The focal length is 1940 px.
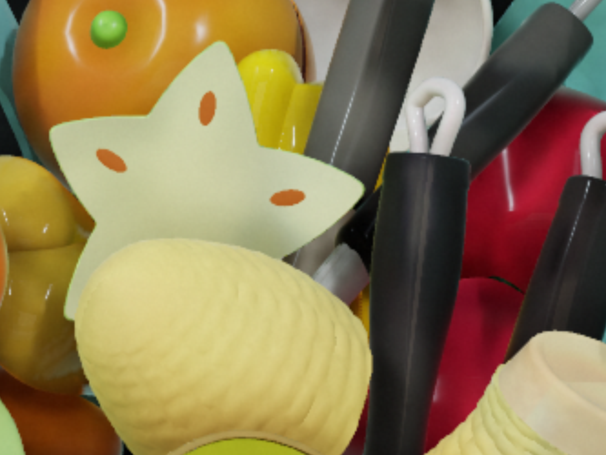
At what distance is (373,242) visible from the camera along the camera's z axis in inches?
11.99

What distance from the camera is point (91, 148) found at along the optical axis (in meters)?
0.301

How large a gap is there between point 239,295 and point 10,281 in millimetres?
62

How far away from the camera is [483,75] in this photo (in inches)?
13.14

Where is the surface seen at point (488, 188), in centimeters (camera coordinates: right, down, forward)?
(3.2, -0.7, 34.1)

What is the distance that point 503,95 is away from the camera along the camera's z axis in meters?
0.332

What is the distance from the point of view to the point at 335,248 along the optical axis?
0.321 metres

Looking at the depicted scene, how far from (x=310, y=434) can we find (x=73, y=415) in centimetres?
6.8

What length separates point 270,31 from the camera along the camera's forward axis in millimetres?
357

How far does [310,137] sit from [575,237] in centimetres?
5.7

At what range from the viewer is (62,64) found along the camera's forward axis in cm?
35.4

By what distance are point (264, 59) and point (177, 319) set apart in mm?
92

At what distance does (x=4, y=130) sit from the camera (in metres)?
0.413

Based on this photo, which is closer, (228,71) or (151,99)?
(228,71)

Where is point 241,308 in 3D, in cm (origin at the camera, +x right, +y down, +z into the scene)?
(-0.9, 1.1, 26.8)

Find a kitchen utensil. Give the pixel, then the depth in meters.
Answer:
(424,217), 0.299 meters
